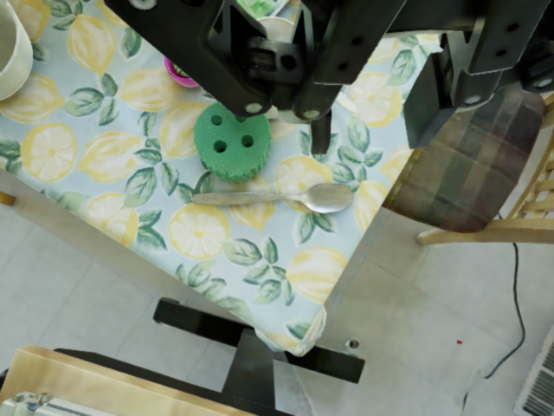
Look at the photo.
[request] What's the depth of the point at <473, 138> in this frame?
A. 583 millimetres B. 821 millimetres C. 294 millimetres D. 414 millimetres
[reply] B
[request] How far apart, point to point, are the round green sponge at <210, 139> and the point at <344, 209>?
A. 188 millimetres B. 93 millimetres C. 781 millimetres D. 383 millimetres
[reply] A
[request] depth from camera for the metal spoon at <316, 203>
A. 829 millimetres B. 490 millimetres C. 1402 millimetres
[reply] B
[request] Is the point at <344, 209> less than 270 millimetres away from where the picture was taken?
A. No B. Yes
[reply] A
